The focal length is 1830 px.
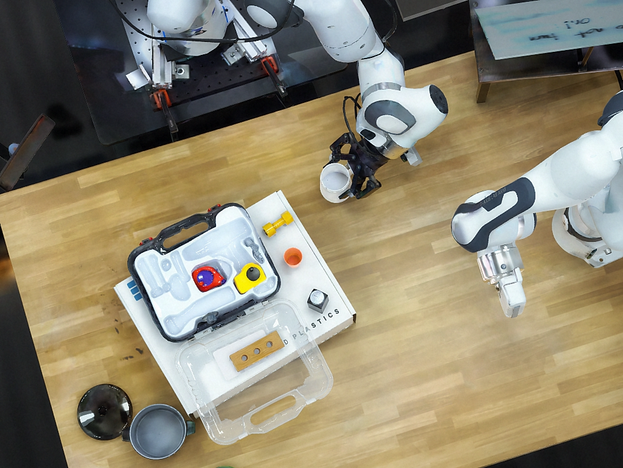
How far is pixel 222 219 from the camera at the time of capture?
12.904 ft

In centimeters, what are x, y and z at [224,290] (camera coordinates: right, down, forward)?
(-18.6, 12.1, 391.5)

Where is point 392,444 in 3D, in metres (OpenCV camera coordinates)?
(0.178, 0.460, 3.993)

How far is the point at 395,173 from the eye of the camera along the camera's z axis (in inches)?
162.42

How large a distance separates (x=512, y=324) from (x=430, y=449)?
1.091 feet

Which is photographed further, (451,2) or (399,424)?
(399,424)

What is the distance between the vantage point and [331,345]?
4.042 metres

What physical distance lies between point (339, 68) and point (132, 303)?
2.400ft

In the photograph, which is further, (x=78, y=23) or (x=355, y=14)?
(x=78, y=23)

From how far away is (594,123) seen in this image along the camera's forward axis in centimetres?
414.5

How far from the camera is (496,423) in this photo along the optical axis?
4.000 m

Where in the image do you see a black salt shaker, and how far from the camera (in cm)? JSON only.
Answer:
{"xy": [319, 305], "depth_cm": 388.9}

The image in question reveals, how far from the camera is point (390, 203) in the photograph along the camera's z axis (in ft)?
13.487

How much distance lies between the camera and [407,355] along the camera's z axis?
403.5cm

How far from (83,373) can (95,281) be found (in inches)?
8.19

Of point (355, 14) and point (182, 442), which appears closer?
point (355, 14)

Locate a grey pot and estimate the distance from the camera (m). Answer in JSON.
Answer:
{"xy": [148, 429], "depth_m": 4.005}

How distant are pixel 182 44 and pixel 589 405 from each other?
1205 mm

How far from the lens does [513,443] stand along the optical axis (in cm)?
399.0

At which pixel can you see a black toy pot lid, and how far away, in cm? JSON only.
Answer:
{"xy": [108, 418], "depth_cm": 399.7}
